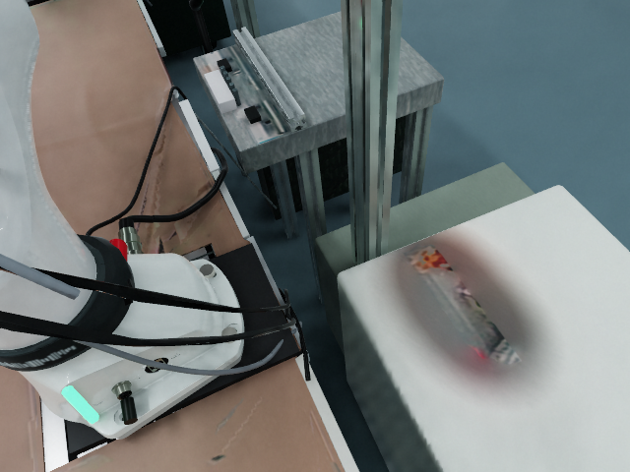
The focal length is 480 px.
What depth would a depth sensor at the camera report for point (121, 459)?
The depth is 47.5 centimetres.

What depth would a depth sensor at the camera report for point (434, 225)?
The depth is 104.4 centimetres.

What depth would a depth sensor at the camera report for point (583, 429)?
The depth is 65.5 centimetres.

What depth would a depth sensor at the camera report for point (552, 223)?
The depth is 86.2 centimetres.

What depth would a depth sensor at the camera report for point (460, 127)?
The depth is 181.4 centimetres.

